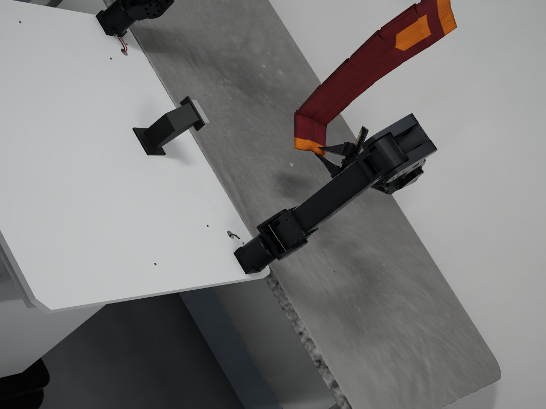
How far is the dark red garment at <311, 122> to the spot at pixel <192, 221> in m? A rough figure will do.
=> The distance from the dark red garment at <311, 122> to the spot at pixel <192, 221> is 0.4 m.
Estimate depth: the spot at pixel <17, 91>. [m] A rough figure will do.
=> The distance between the lens and the spot at pixel <17, 91> is 2.1 m.
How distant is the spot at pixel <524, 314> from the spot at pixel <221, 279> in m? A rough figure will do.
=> The spot at pixel <524, 314> lies at a distance from the spot at pixel <221, 279> of about 1.1 m.
